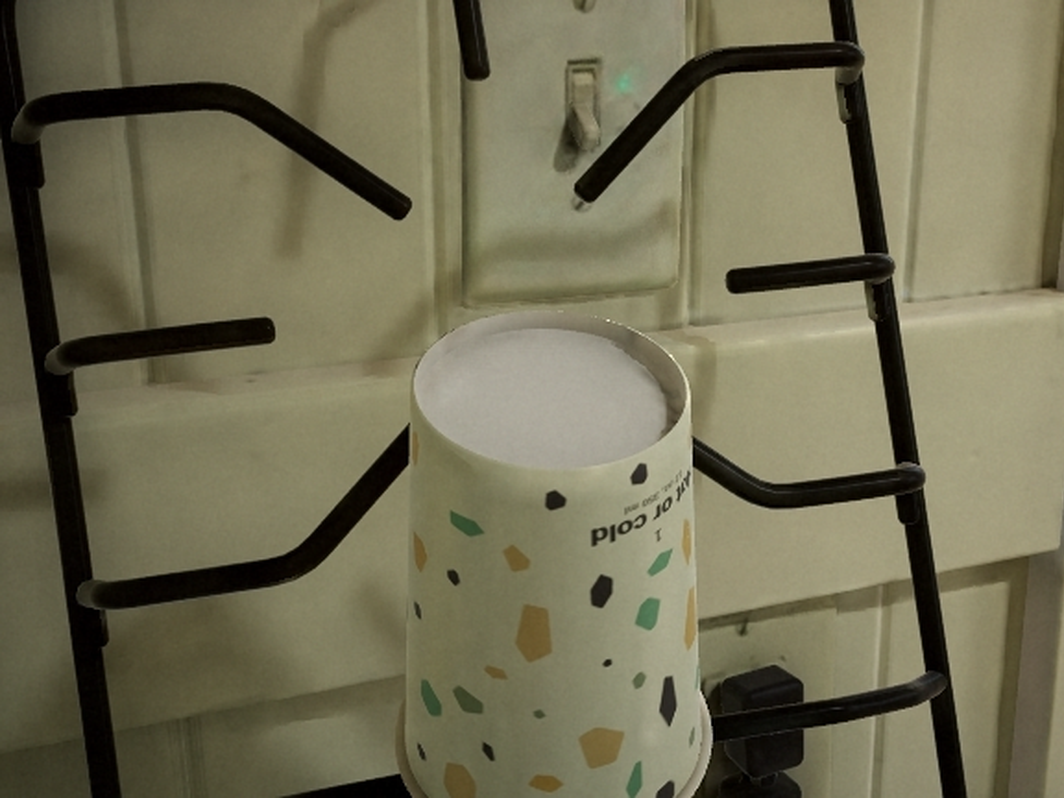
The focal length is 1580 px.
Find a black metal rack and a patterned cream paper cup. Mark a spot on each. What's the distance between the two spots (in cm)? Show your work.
Black metal rack: at (21, 167), depth ≈ 39.0 cm
Patterned cream paper cup: at (555, 645), depth ≈ 34.0 cm
Gap across the image ≈ 17.6 cm
Depth gap = 39.0 - 34.0 = 5.0 cm
Total distance = sqrt(gap across the image^2 + depth gap^2) = sqrt(17.6^2 + 5.0^2) = 18.3 cm
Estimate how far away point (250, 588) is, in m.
0.38
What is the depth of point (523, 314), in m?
0.36
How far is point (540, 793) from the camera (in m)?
0.36
